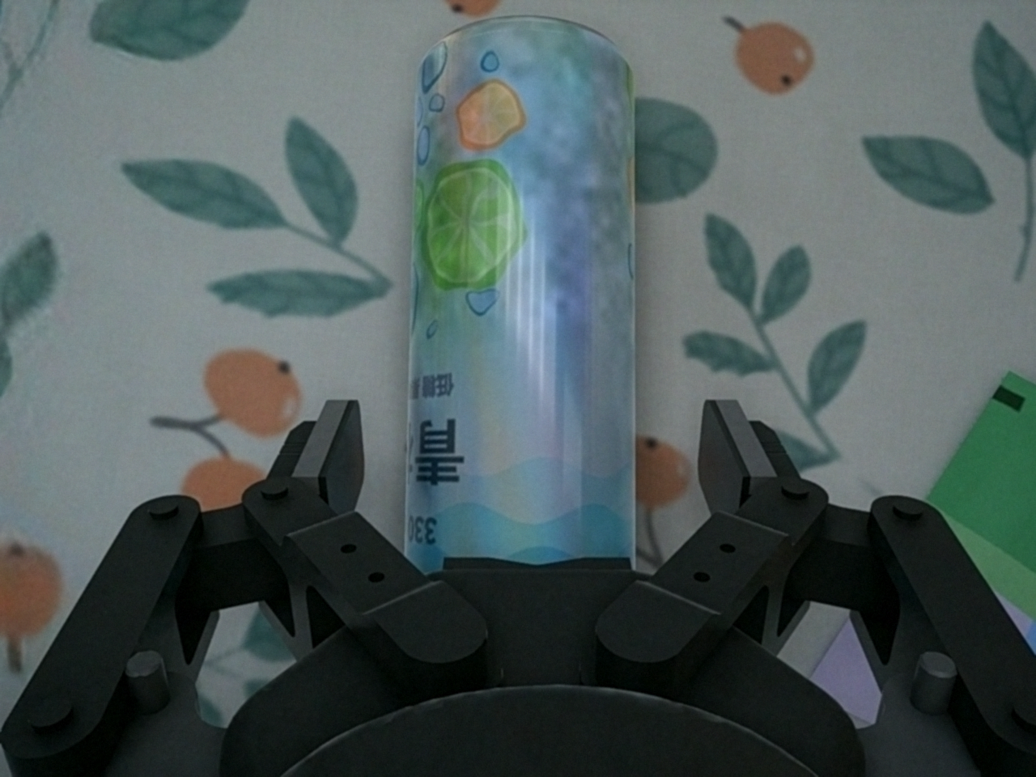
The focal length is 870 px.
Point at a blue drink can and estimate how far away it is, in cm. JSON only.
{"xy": [507, 482], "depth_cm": 18.7}
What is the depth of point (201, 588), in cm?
15.6
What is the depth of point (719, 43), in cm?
25.5
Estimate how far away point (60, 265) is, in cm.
25.0
